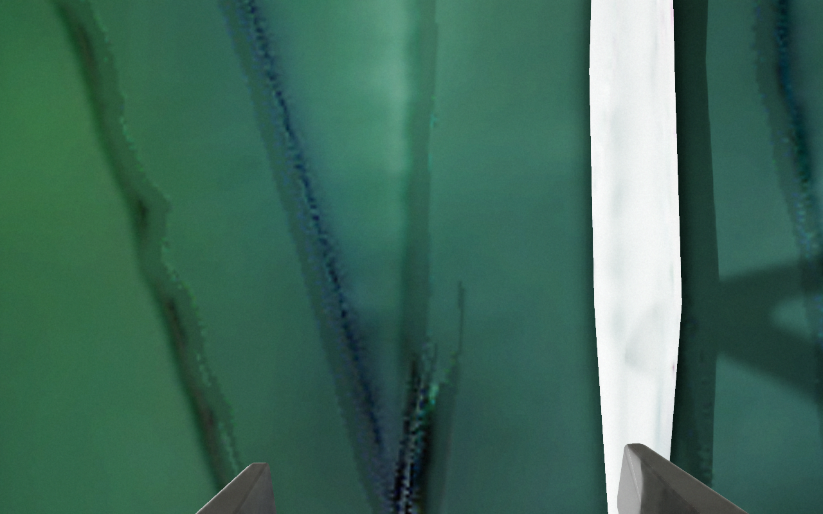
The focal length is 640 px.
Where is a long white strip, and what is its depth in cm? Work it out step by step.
Position in the image: (643, 36)
Endpoints: (593, 257), (680, 255)
Size in pixels = √((680 - 593)² + (257 - 255)²) = 87 px
True size ≈ 2.3 cm
Distance = focal length × true size / size in pixels = 640 × 2.3 / 87 = 16.9 cm
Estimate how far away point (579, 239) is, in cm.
17.9
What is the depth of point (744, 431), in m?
0.18
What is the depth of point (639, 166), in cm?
16.6
